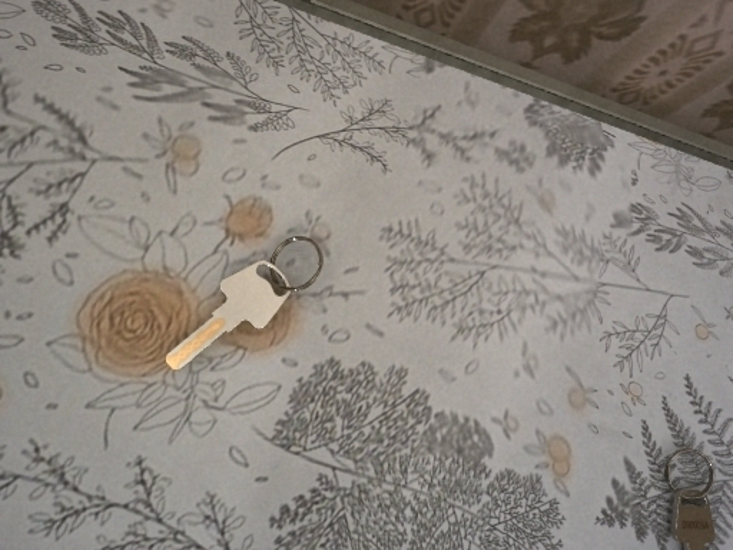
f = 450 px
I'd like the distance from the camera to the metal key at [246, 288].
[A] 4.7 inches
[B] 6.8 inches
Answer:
B
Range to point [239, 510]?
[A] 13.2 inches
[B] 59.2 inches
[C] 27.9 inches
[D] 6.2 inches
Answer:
D
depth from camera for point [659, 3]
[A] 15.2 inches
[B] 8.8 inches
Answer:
B
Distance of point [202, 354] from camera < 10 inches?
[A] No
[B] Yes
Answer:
B
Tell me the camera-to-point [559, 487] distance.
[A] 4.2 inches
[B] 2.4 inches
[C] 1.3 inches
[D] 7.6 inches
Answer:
D
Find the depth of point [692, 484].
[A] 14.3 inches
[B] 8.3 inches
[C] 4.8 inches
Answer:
B
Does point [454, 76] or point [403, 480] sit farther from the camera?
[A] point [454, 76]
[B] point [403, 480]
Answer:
A
